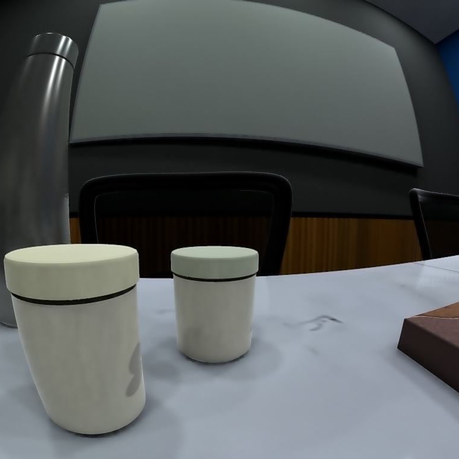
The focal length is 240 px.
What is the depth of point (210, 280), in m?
0.12
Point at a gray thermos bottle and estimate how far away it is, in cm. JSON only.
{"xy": [31, 188], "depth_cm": 14.6}
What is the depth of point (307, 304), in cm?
21.7
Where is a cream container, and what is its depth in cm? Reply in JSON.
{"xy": [219, 309], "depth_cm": 12.2}
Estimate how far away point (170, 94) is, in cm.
114.1
